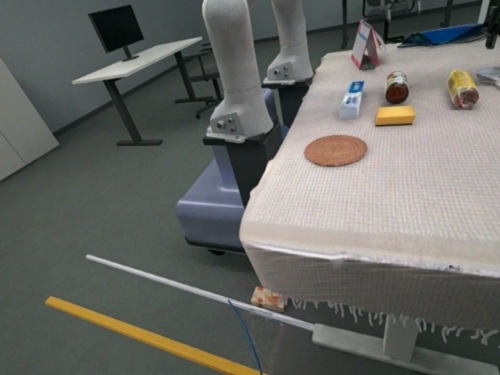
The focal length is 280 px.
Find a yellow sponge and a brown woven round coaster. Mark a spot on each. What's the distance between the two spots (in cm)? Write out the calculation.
Yellow sponge: pixel (384, 114), depth ≈ 76.8 cm
Brown woven round coaster: pixel (326, 155), depth ≈ 70.9 cm
Difference in the image plane ≈ 21.3 cm
Depth difference = 76.8 − 70.9 = 5.9 cm
Distance = √(difference in the image plane² + depth difference²) = √(21.3² + 5.9²) = 22.1 cm
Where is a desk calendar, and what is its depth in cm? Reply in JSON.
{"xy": [366, 33], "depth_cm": 114.9}
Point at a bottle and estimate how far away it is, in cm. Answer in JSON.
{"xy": [461, 83], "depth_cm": 75.8}
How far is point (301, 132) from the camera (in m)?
0.851
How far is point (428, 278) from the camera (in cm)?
43.6
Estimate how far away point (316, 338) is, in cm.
103.6
